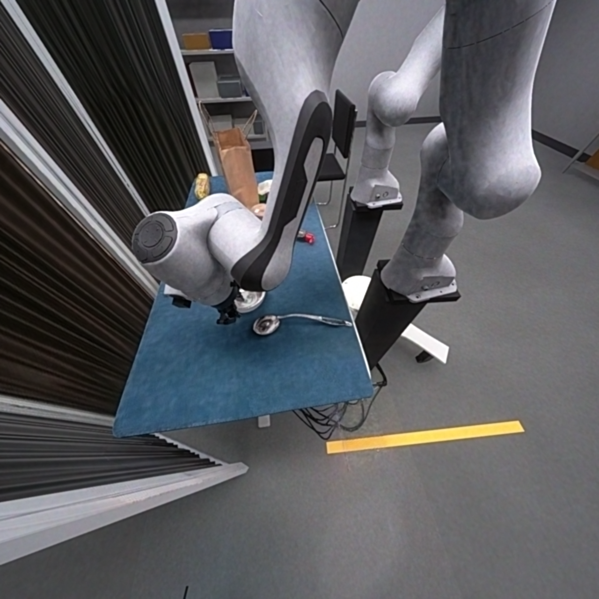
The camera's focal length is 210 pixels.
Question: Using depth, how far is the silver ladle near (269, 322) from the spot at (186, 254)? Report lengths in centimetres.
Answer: Approx. 36.3 cm

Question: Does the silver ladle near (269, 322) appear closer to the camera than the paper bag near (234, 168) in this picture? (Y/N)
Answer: Y

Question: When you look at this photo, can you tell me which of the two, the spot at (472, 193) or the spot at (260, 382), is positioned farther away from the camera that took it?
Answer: The spot at (260, 382)

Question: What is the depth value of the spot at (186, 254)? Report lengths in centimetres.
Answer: Approx. 28.6 cm

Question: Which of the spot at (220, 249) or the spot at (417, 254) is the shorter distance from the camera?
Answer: The spot at (220, 249)

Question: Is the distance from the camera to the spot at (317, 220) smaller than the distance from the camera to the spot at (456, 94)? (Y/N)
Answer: N

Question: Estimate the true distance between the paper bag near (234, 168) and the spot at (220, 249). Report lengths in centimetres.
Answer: Approx. 60.2 cm

